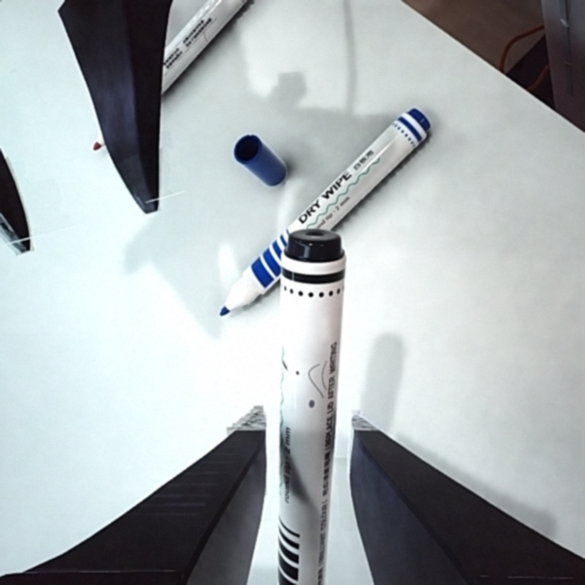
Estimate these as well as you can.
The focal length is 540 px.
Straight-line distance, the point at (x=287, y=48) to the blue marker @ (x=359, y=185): 4.0 inches.
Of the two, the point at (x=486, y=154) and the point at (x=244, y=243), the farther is the point at (x=244, y=243).
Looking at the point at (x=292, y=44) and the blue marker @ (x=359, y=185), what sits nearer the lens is the blue marker @ (x=359, y=185).
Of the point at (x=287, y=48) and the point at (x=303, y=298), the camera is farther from the point at (x=287, y=48).
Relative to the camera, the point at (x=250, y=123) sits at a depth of 11.7 inches.
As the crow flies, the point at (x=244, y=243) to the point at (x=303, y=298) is 6.5 inches.
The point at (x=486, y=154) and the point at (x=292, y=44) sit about 4.9 inches from each other.
